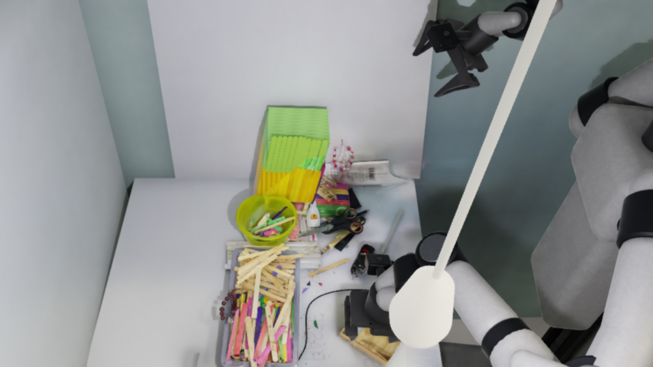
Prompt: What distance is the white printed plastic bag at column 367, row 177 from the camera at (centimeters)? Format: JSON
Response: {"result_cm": 142.9}

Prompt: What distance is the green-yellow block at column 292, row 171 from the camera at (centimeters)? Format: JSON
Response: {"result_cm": 124.5}

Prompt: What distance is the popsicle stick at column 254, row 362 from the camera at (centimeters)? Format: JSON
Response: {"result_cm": 106.1}

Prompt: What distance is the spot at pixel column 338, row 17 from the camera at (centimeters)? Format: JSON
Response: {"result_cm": 112.8}

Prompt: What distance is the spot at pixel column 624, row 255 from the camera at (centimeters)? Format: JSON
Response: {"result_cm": 69.2}

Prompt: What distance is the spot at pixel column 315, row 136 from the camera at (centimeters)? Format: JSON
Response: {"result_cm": 120.5}

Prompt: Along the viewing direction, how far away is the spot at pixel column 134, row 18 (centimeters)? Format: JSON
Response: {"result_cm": 109.8}

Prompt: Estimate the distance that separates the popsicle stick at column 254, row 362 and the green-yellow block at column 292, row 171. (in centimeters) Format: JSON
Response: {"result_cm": 39.6}

